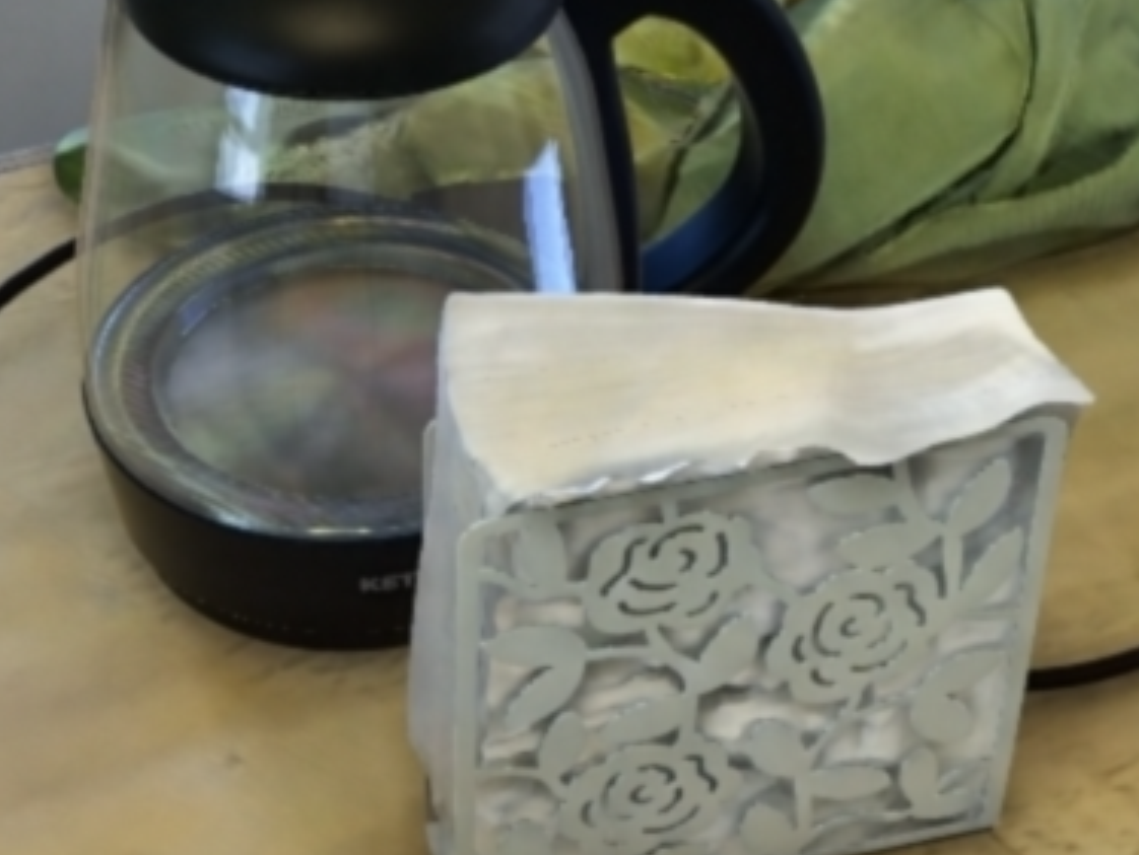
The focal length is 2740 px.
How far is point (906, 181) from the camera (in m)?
0.948
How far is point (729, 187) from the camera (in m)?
0.852
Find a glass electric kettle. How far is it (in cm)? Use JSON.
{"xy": [351, 104], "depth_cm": 70.1}
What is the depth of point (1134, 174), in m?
0.987
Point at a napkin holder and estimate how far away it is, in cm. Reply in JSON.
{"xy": [772, 698], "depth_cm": 71.2}
